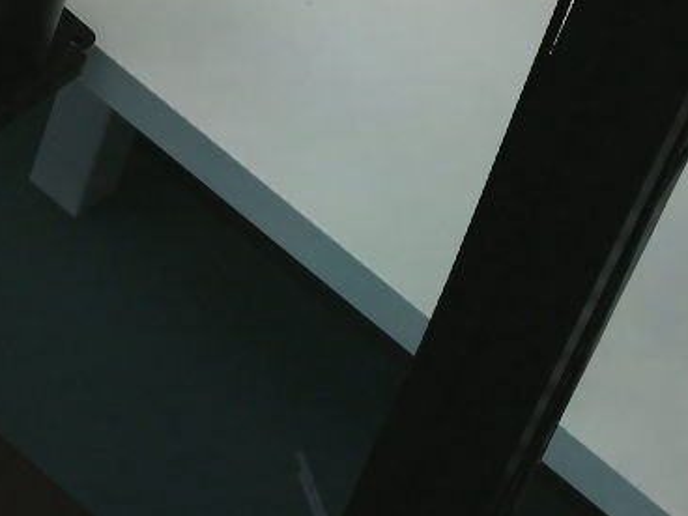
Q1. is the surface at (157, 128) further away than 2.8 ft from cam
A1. yes

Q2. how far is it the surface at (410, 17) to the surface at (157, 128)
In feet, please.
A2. Straight line: 0.4 ft.

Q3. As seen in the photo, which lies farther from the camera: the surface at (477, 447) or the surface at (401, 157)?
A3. The surface at (401, 157), by depth.

